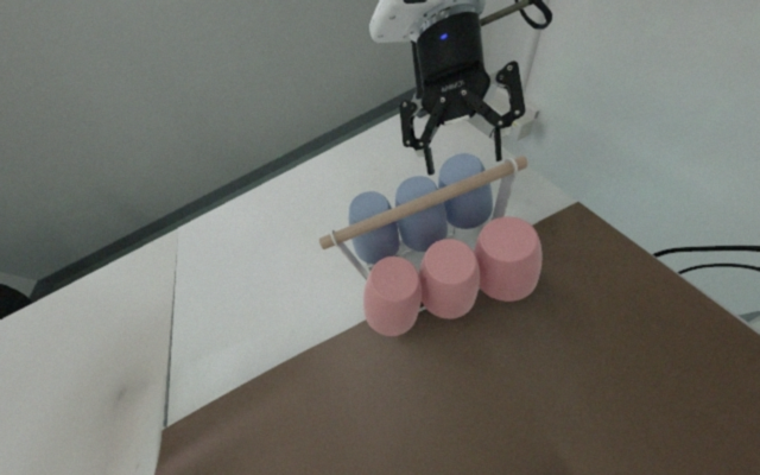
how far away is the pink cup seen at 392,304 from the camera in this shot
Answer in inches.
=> 9.4 in
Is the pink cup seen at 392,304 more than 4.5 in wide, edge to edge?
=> no
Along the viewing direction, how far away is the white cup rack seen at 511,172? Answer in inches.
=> 10.2 in
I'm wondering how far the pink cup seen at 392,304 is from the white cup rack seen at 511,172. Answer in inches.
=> 7.7 in
